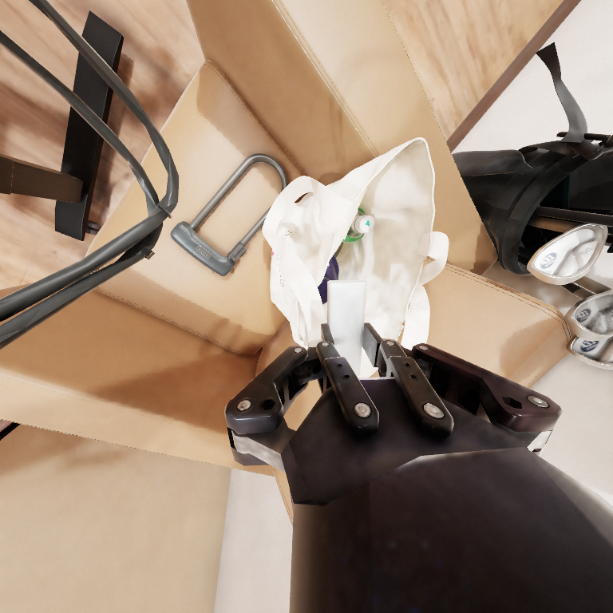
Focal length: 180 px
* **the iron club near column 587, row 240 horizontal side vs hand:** right
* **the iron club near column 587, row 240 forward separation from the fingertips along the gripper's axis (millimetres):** 90
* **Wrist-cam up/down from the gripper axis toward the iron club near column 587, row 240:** up
